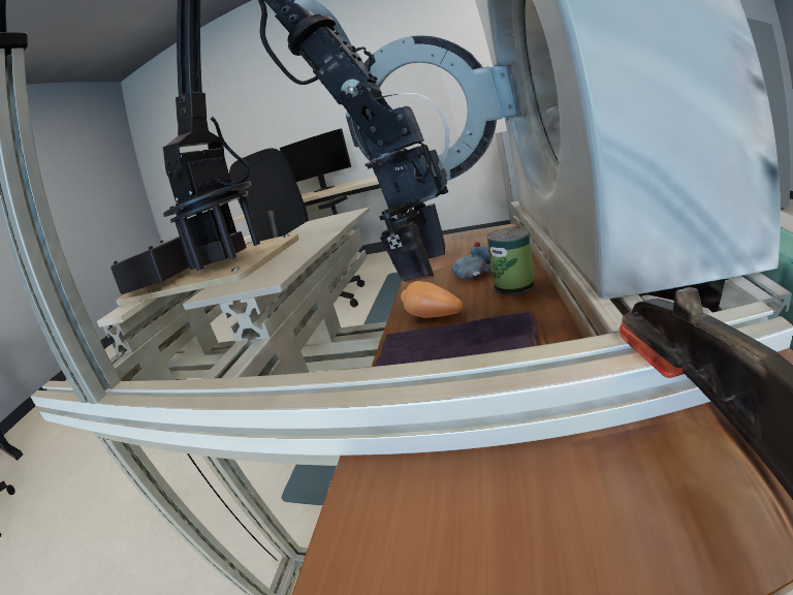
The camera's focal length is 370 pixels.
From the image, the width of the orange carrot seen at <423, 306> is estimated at 1.2in.
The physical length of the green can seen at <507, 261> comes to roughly 2.7in.
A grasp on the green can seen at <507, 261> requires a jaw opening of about 1.6in.
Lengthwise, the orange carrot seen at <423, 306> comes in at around 2.3in.
